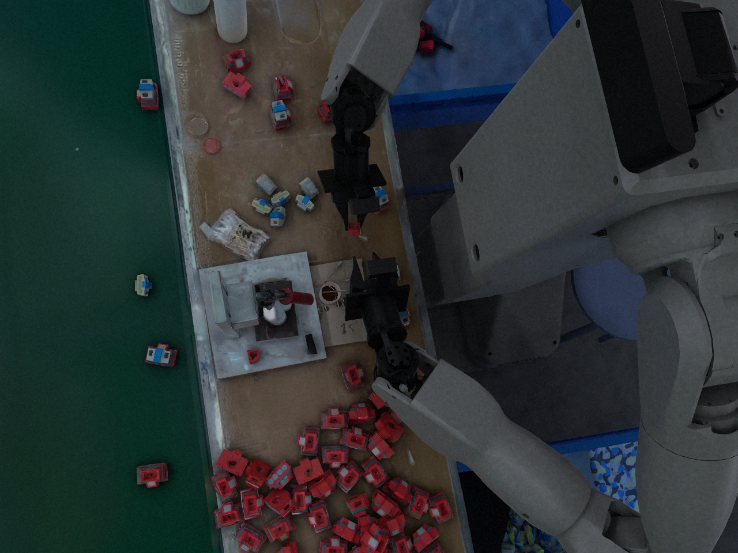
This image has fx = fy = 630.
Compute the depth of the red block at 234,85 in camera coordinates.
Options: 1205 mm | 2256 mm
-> 1205 mm
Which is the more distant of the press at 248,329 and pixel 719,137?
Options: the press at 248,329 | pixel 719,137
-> the press at 248,329
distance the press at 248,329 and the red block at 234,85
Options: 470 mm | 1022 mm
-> 470 mm
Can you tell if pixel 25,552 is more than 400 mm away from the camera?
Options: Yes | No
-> Yes
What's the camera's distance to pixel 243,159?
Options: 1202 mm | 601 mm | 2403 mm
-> 1202 mm
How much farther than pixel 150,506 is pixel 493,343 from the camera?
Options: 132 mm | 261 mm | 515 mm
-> 515 mm
